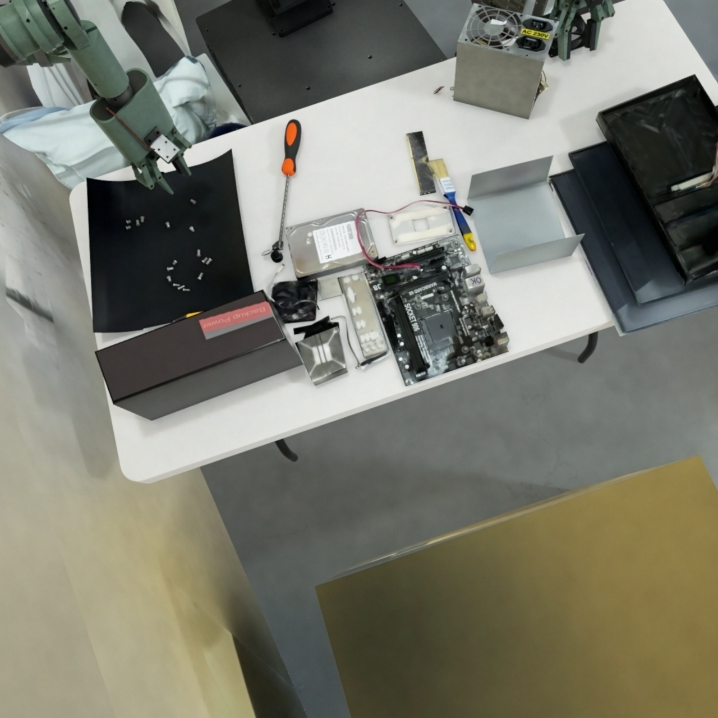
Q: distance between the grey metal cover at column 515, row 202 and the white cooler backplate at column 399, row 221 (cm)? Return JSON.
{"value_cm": 20.6}
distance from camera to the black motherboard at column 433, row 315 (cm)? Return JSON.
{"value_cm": 96.4}
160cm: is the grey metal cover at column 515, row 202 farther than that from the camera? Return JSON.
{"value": false}
